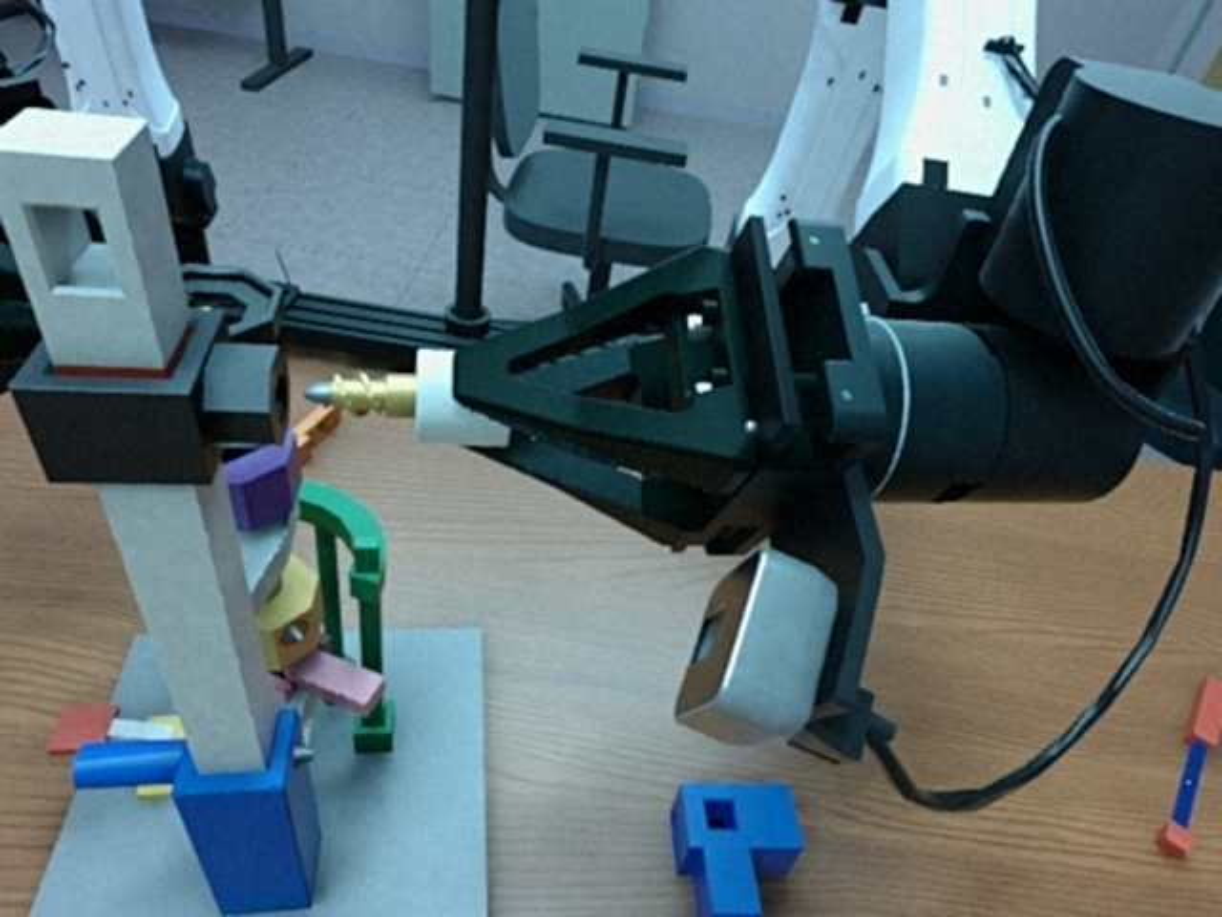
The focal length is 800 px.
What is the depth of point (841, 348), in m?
0.197
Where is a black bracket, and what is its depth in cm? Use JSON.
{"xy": [231, 377], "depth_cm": 20.0}
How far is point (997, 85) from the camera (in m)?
0.306
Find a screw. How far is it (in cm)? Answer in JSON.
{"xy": [377, 396], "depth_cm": 21.4}
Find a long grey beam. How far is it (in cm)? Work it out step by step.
Location: (149, 323)
Edges: (62, 113), (120, 378)
Span in pixels = √((120 − 62)² + (378 − 113)²) = 271 px
Real span ≈ 5.8 cm
Depth = focal length × real span ÷ span in pixels = 800 × 5.8 ÷ 271 = 17.1 cm
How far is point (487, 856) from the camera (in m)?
0.412
